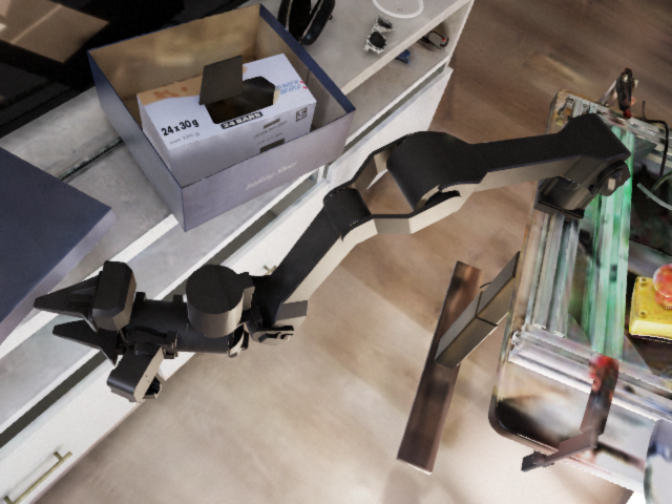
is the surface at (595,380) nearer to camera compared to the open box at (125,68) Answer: Yes
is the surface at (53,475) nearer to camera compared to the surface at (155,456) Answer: Yes
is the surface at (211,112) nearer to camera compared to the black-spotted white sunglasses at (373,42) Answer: Yes
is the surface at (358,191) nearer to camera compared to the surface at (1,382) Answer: Yes
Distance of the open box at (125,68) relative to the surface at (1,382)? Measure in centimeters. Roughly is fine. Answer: ~54 centimetres
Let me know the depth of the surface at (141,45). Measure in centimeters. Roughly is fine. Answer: I'd estimate 84 centimetres.
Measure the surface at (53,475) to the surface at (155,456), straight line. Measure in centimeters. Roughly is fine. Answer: Roughly 24 centimetres in a straight line.
